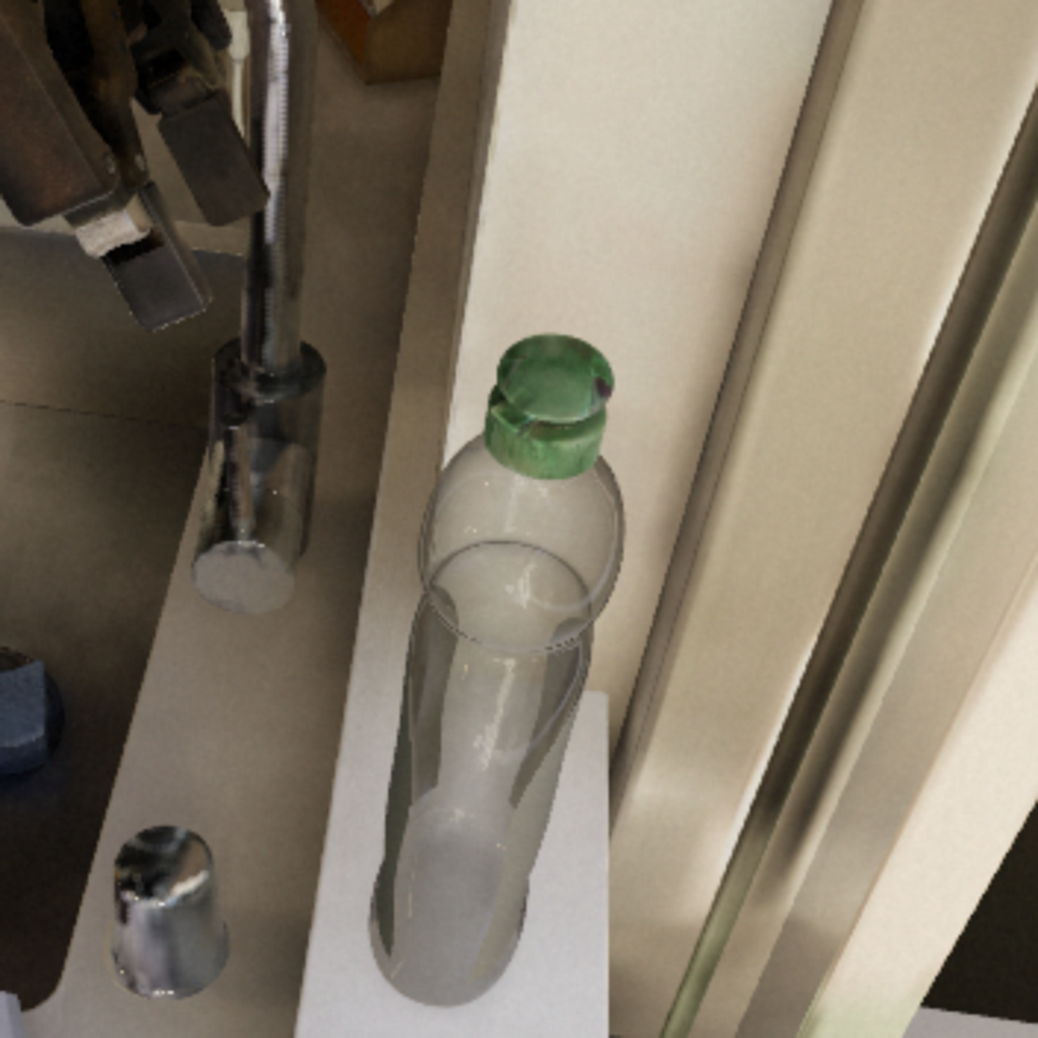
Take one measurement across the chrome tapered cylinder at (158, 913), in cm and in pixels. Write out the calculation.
Actual size: about 4.0 cm
Endpoints: (114, 913), (219, 913)
Size in the image = 219 - 114 = 105 px
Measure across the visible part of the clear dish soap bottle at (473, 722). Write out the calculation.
Actual size: about 4.6 cm
Endpoints: (400, 708), (566, 741)
Size in the image = sqrt((566 - 400)^2 + (741 - 708)^2) = 169 px
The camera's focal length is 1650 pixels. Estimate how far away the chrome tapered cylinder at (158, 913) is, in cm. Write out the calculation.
Depth = focal length * actual size / size in the image = 1650 * 4.0 / 105 = 62.9 cm
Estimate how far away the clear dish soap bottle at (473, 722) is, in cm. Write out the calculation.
Depth = focal length * actual size / size in the image = 1650 * 4.6 / 169 = 44.9 cm
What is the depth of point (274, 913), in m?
0.674
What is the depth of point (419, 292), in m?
0.825
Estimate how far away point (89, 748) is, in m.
0.953
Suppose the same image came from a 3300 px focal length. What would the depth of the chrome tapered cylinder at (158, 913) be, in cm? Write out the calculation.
Depth = focal length * actual size / size in the image = 3300 * 4.0 / 105 = 125.7 cm
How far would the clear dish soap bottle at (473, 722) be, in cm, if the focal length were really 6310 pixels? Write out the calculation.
Depth = focal length * actual size / size in the image = 6310 * 4.6 / 169 = 171.8 cm
